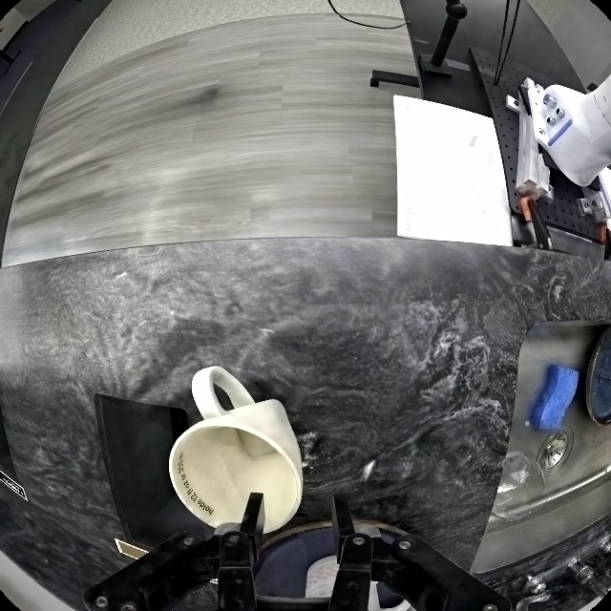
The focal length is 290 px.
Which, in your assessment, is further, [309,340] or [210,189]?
[210,189]

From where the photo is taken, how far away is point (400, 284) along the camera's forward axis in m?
0.268

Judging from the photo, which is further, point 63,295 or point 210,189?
point 210,189

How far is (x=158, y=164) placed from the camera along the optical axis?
1.227 metres

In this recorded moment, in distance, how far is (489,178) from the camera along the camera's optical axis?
1.253 ft

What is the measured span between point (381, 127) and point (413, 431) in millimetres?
1356

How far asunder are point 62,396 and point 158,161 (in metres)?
1.348

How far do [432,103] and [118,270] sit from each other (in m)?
0.565

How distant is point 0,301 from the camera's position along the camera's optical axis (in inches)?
12.16

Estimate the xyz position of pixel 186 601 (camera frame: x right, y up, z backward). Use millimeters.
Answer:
(-193, -481, -257)

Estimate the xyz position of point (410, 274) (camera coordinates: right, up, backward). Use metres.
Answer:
(0.103, 0.030, -0.268)

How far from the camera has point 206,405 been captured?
17.1cm

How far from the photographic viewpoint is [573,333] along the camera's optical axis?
0.372 m

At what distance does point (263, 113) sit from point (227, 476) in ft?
4.903

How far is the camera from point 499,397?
0.832 ft

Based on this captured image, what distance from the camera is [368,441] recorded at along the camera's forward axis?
0.261 metres

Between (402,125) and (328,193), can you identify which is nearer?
(402,125)

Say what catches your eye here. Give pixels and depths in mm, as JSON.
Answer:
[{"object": "blue sponge", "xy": [549, 403], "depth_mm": 355}, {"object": "cream mug", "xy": [235, 465], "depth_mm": 238}, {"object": "sink drain strainer", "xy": [548, 457], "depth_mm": 388}]
